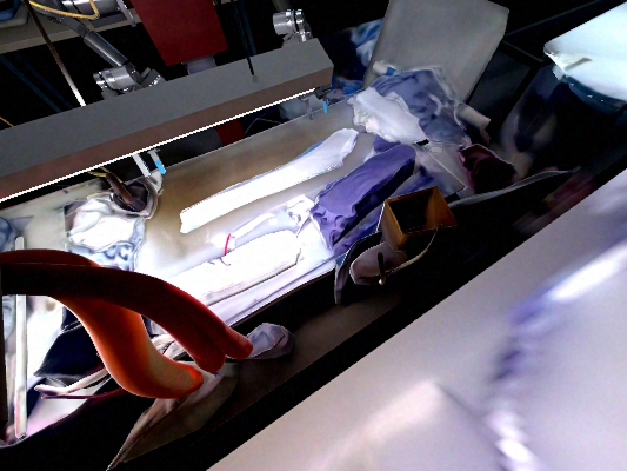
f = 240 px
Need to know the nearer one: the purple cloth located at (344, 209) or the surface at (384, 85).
purple cloth located at (344, 209)
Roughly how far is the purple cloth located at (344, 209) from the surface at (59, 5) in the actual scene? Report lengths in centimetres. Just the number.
109.7
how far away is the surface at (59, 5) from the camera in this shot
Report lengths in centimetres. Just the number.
84.7
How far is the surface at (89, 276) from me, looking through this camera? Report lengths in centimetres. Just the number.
23.2
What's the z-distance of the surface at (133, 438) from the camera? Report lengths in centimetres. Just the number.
64.0
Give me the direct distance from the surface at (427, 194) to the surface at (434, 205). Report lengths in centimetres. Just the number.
3.9
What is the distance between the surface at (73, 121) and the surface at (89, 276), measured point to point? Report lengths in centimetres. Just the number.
18.5
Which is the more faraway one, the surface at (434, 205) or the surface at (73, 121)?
surface at (434, 205)
